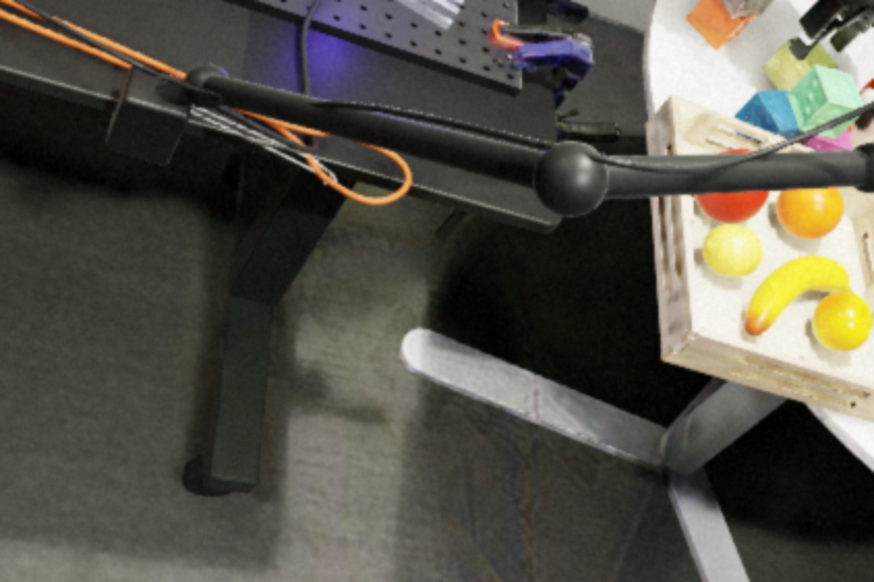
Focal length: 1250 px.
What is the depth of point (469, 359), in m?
1.97
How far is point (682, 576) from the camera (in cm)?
196.7
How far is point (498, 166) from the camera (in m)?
0.71
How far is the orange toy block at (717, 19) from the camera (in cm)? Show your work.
Real size: about 6.1 cm
Edges: (698, 3), (736, 35)
Apparent size = sqrt((736 - 698)^2 + (35 - 3)^2) = 50 px
Depth = focal length * real size / apparent size = 1250 * 6.1 / 50 = 152.5 cm
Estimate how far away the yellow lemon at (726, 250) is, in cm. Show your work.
Real size: about 5.9 cm
Edges: (702, 250), (762, 250)
Apparent size = 762 - 702 = 60 px
Depth = focal length * real size / apparent size = 1250 * 5.9 / 60 = 122.9 cm
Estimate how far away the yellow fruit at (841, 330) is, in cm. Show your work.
Real size: about 6.0 cm
Edges: (841, 292), (841, 352)
Apparent size = 352 - 292 = 60 px
Depth = focal length * real size / apparent size = 1250 * 6.0 / 60 = 125.0 cm
